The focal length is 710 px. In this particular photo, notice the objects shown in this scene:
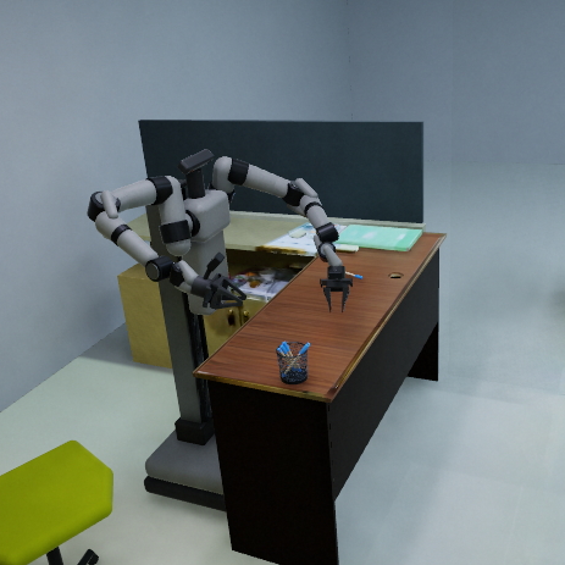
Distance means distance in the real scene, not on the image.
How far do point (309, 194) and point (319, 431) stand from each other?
0.820 m

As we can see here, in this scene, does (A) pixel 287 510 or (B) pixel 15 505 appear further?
(A) pixel 287 510

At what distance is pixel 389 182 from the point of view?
3189 millimetres

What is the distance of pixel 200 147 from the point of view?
11.641 feet

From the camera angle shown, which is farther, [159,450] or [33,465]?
[159,450]

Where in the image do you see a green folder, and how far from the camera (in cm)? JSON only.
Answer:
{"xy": [393, 236], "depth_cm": 308.7}

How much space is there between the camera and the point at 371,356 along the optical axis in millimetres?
2401

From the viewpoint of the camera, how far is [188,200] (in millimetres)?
2348

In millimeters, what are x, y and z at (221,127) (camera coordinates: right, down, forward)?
(-298, -757, 3452)

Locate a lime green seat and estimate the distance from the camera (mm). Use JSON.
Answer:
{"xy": [15, 533], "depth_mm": 1981}

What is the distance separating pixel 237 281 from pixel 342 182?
68.3 cm

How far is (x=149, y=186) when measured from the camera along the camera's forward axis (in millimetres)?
2198

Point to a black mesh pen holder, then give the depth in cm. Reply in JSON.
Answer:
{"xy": [298, 375], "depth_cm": 211.7}

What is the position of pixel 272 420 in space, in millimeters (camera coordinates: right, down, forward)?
(-30, 423, 2167)

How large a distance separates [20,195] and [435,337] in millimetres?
2111

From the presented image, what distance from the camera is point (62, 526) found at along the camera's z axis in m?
1.998

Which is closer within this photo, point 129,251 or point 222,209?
point 129,251

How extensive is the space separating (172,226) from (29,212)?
5.143ft

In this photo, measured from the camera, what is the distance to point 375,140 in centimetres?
314.1

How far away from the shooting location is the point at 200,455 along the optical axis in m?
2.692
